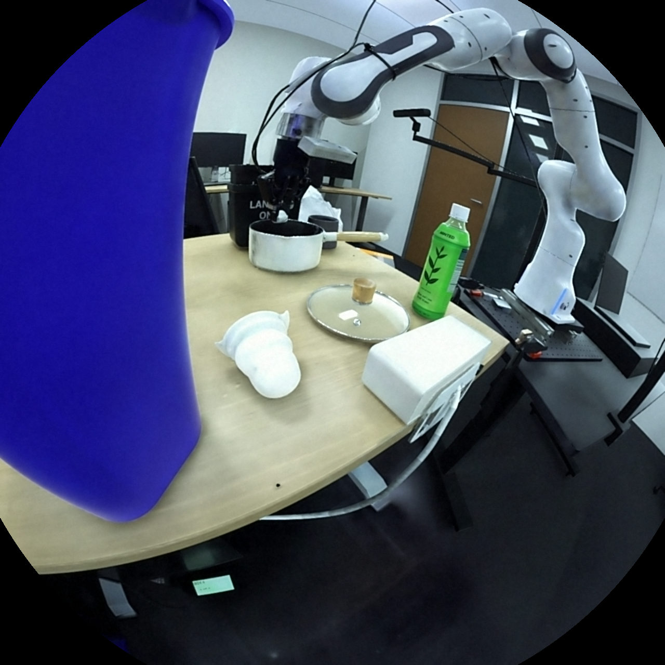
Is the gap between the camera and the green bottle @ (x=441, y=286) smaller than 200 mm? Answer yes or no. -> No
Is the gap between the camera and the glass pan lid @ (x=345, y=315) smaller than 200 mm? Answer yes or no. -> No
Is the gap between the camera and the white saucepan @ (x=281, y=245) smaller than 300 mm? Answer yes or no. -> No
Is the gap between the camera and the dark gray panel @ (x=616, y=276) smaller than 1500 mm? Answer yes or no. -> Yes
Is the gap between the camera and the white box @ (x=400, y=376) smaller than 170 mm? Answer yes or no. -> No
